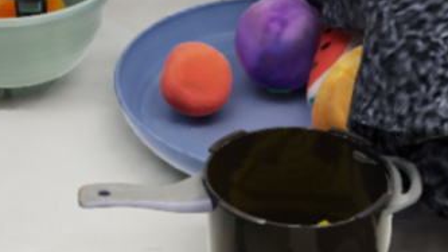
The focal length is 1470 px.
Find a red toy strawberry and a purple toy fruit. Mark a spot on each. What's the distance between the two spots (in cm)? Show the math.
Red toy strawberry: at (197, 93), depth ≈ 103.7 cm
Purple toy fruit: at (263, 54), depth ≈ 105.8 cm
Difference in the image plane ≈ 5.4 cm
Depth difference = 105.8 − 103.7 = 2.1 cm
Distance = √(difference in the image plane² + depth difference²) = √(5.4² + 2.1²) = 5.8 cm
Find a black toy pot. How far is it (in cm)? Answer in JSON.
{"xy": [261, 251], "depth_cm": 85.2}
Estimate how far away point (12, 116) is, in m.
1.06
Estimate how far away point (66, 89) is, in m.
1.09
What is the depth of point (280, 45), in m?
1.06
